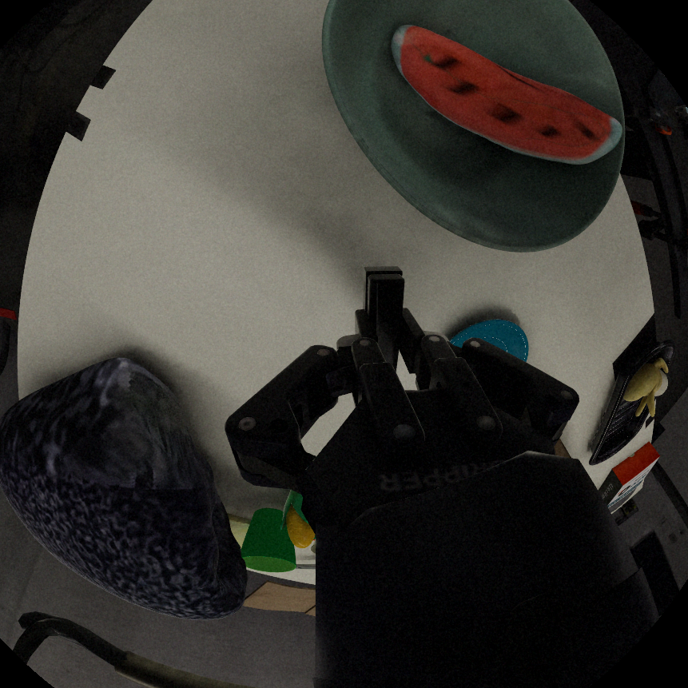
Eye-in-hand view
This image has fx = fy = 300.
Input: What distance is the toy watermelon slice at [432, 76] from the camera at? Answer in a sentence.
Output: The camera is separated from the toy watermelon slice at [432, 76] by 11.1 cm.
Input: If you measured from the camera, would the plush banana at [649, 379] or the black tray at [612, 434] be closer? Answer in a sentence.
Output: Between the plush banana at [649, 379] and the black tray at [612, 434], the one closer to the camera is the plush banana.
Input: The brown cardboard box at [273, 595] and point [310, 206]: which is further from the camera? Answer in a sentence.
Output: For the brown cardboard box at [273, 595] versus point [310, 206], the deeper object is the brown cardboard box at [273, 595].
Input: Which is farther from the spot the photo was taken from, point [132, 340] or point [259, 109]? Answer in a sentence.
Output: Checking point [132, 340] against point [259, 109], the farther from the camera turns out to be point [132, 340].
Input: Can you tell how far the dark blue speckled pillow at [82, 494] is from the camera? Answer in a sentence.
Output: Measured from the camera, the dark blue speckled pillow at [82, 494] is 14.0 cm away.
